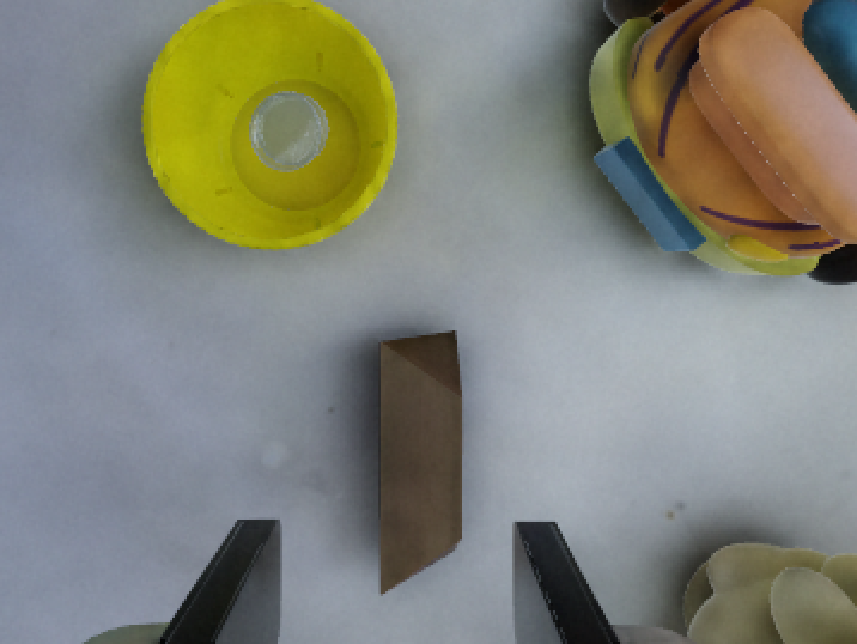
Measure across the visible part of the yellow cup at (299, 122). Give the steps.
Actual size ≈ 5.8 cm
Endpoints: (141, 122), (396, 122)
Apparent size = 396 - 141 = 255 px
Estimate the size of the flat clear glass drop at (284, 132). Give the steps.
Actual size ≈ 2.1 cm
Endpoints: (284, 91), (284, 172)
Apparent size = 172 - 91 = 81 px
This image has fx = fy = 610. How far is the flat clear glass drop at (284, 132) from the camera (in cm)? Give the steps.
Distance from the camera = focal length × actual size / apparent size = 610 × 2.1 / 81 = 15.8 cm
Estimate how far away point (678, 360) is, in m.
0.17
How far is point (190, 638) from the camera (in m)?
0.07
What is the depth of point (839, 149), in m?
0.11
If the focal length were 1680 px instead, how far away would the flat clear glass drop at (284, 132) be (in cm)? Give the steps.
Distance from the camera = focal length × actual size / apparent size = 1680 × 2.1 / 81 = 43.6 cm
